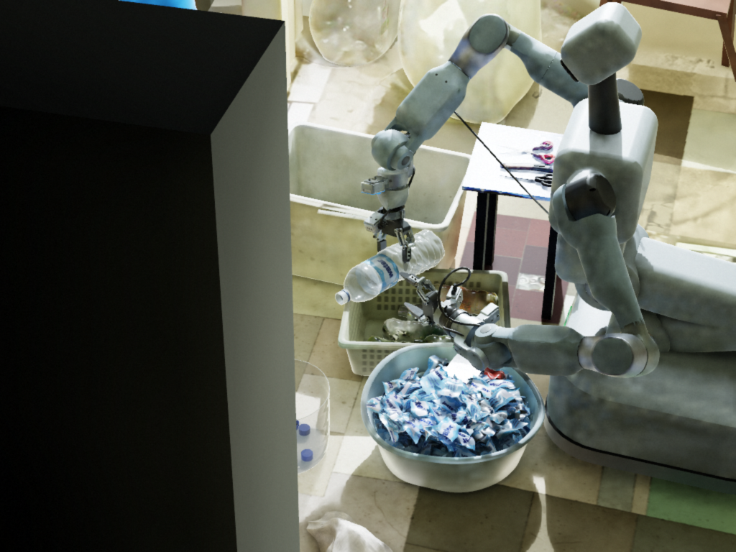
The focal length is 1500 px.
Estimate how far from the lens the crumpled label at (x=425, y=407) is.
Approximately 3.54 m.
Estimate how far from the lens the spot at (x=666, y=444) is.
Approximately 3.48 m.
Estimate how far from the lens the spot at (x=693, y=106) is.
Approximately 5.03 m.
